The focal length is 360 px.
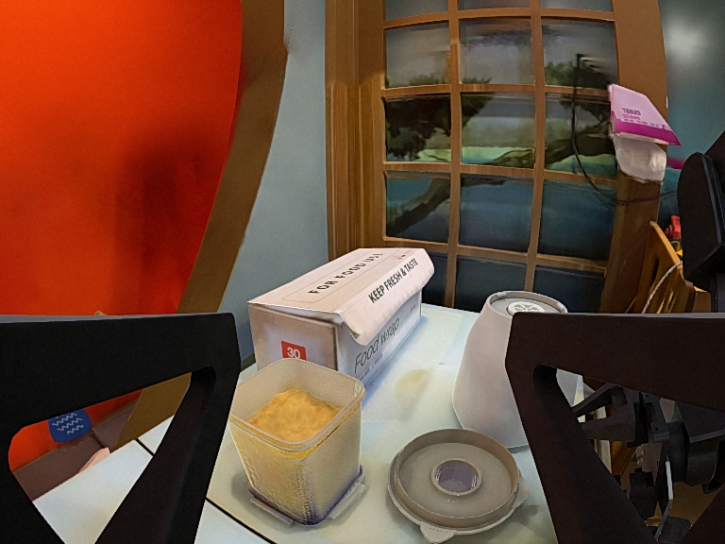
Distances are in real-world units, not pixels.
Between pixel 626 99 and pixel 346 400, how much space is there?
0.679 m

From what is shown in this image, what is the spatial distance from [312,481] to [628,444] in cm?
27.6

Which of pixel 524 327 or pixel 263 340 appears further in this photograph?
pixel 263 340

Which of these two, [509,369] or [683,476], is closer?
[509,369]

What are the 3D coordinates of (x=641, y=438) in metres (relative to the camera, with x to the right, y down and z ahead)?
(0.240, 0.144, 0.220)

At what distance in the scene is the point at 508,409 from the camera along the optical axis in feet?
1.163

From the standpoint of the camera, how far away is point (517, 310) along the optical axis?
0.394 metres

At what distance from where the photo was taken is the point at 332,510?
0.299 m

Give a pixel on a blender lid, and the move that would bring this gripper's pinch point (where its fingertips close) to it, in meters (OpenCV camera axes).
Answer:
[491,489], offset (0.125, 0.201, 0.218)

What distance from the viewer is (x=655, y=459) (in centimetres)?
18.7

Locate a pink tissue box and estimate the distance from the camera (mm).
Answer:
(630, 121), 486 mm

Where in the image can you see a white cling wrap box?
(345, 304)

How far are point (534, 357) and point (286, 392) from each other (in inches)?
13.32

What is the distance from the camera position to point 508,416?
0.356 m

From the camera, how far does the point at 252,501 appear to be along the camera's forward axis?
0.303 metres

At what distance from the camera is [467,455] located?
0.347 meters

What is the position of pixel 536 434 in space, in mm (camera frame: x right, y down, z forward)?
(35, 32, 61)

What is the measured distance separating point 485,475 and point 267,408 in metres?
0.235

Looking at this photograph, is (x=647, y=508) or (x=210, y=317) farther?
(x=647, y=508)

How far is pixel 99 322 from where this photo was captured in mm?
33
